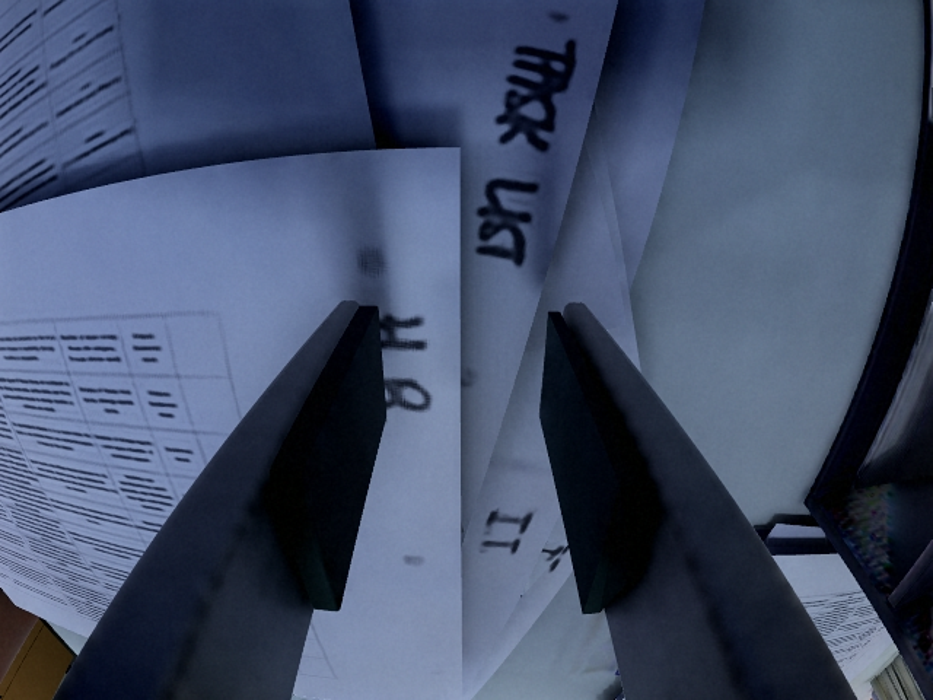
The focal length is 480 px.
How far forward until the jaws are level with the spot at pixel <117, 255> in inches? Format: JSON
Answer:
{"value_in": 0.5}
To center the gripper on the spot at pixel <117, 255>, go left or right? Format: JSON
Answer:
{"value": "left"}
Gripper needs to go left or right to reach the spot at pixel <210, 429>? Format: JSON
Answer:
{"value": "left"}
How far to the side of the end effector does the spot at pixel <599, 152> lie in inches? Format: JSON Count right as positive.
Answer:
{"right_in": 1.2}
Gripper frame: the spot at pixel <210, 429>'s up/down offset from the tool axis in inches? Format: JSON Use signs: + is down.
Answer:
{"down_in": 1.0}
